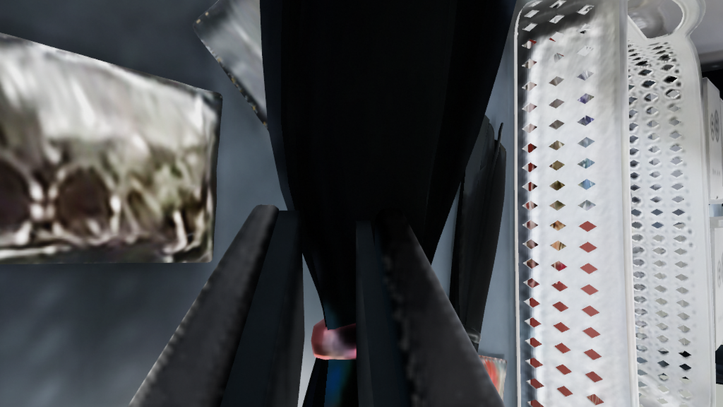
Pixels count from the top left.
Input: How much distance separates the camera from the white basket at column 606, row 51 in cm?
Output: 28.8 centimetres.
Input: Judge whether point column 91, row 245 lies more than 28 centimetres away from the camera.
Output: No.
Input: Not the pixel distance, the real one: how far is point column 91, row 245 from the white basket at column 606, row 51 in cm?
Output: 27.3 centimetres.
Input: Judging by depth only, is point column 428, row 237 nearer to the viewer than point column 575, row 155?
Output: Yes.
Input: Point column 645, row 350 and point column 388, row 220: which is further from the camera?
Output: Point column 645, row 350.
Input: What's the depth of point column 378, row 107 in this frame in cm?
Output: 7.1 centimetres.
